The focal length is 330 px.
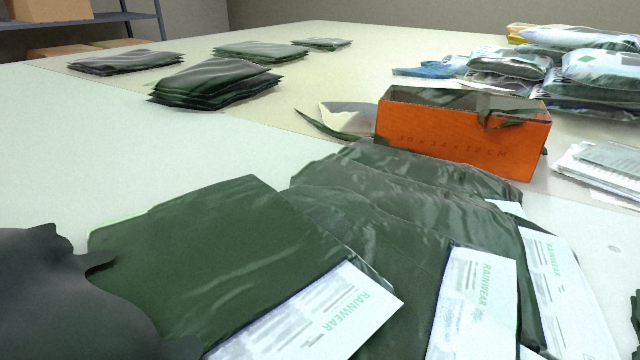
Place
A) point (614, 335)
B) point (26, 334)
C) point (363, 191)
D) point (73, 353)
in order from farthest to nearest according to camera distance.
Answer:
1. point (363, 191)
2. point (614, 335)
3. point (26, 334)
4. point (73, 353)

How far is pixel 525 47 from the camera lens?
45.03 inches

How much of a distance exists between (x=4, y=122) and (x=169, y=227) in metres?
0.707

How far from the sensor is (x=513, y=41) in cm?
209.7

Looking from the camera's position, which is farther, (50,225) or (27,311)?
(50,225)

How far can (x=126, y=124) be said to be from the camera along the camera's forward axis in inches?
32.31

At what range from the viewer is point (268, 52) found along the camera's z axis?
1.405 m

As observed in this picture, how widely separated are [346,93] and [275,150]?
477mm

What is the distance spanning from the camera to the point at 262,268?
383 millimetres

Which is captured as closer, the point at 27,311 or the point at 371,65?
the point at 27,311

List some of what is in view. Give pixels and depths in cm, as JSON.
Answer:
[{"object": "folded dark green garment", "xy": [204, 79], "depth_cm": 91.4}, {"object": "rainwear pack", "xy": [538, 70], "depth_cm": 102.2}, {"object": "blue cloth", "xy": [433, 68], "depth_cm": 133.9}]

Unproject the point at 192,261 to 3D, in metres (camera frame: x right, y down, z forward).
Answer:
(-0.152, 0.097, 0.396)

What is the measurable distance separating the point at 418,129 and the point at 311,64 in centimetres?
94.3

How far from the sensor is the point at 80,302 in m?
0.295

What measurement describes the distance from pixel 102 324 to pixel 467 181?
532 millimetres

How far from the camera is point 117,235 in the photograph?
1.440 ft

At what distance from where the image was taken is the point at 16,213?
50.6 centimetres

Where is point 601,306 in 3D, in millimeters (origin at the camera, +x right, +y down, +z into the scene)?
(325, 146, 383)
